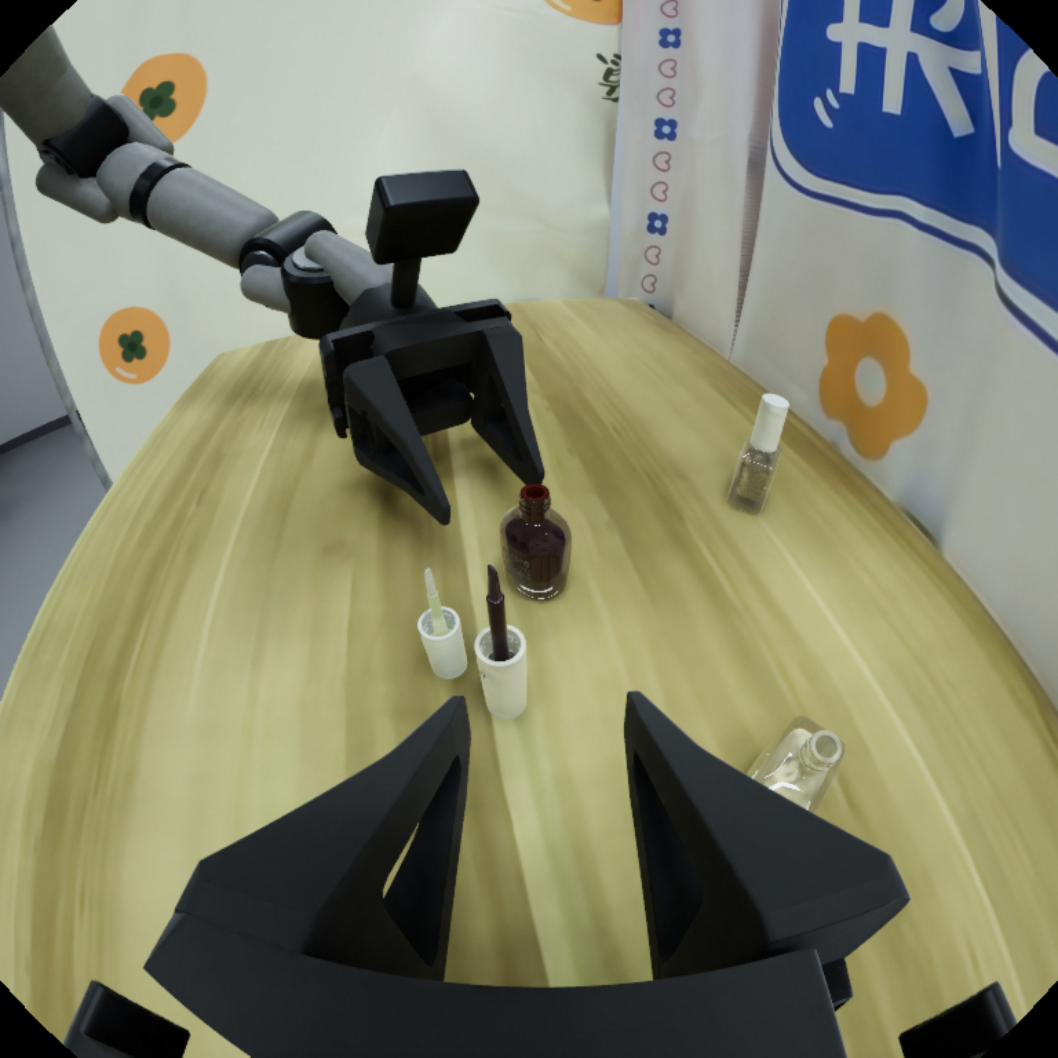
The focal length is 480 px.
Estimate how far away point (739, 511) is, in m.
0.26
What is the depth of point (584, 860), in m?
0.13
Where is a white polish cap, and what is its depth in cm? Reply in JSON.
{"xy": [768, 416], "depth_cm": 23.1}
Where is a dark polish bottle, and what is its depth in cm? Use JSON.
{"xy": [544, 553], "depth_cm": 19.5}
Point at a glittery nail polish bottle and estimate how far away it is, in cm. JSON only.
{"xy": [755, 464], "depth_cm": 24.3}
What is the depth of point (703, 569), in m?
0.23
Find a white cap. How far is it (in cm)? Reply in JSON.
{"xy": [507, 671], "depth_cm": 14.9}
